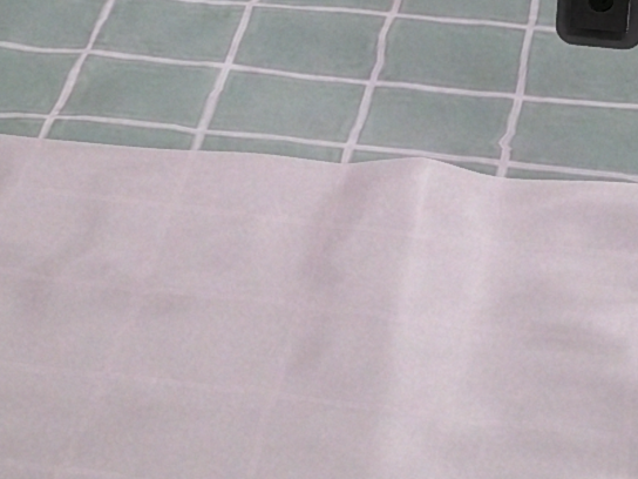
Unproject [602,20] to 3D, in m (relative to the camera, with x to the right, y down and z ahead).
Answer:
(0.069, -0.054, 0.597)

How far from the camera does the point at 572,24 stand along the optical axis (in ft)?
1.968

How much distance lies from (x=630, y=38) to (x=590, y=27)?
1.2 cm

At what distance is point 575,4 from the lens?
0.596m

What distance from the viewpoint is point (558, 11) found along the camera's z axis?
605 mm

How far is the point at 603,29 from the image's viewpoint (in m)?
0.599

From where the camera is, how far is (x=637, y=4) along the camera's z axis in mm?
600

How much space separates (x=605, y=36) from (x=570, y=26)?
0.035 ft

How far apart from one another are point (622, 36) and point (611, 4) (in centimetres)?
1.2

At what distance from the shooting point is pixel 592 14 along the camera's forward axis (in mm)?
597

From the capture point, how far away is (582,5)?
596mm

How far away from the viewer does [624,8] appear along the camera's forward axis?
594 millimetres

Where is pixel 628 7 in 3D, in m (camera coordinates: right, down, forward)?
(0.075, -0.056, 0.594)

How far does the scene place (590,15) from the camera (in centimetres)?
59.7

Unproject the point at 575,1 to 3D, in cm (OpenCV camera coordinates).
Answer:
(6.3, -5.8, 59.6)
